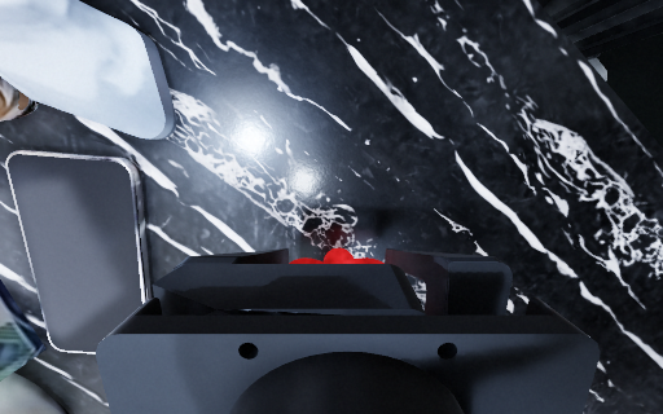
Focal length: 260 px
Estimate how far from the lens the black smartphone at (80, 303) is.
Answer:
I'd estimate 18.0 centimetres.
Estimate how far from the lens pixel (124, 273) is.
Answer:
I'd estimate 17.5 centimetres.
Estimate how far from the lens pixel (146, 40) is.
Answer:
I'd estimate 14.2 centimetres.
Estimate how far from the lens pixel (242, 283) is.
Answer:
I'd estimate 7.2 centimetres.
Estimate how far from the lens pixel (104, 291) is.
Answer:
I'd estimate 17.8 centimetres.
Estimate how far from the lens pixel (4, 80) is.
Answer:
I'd estimate 14.4 centimetres.
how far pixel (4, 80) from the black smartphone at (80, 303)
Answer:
Estimated: 14.0 centimetres.
